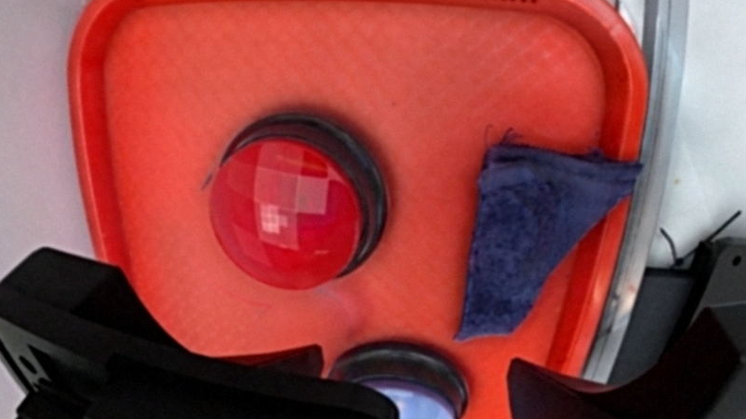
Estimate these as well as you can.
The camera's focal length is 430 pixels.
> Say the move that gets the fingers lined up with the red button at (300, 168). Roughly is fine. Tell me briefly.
0.05m to the left and 0.05m up, roughly.
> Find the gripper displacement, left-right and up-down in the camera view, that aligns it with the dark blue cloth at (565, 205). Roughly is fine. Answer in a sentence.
That's 0.06m to the right and 0.04m up.
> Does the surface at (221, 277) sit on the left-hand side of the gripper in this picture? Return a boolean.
True
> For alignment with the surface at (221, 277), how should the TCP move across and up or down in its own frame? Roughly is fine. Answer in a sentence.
Shift 0.12m to the left and 0.03m down.
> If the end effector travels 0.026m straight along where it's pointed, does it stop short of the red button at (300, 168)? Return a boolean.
True
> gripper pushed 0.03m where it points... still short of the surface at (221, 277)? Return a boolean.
True
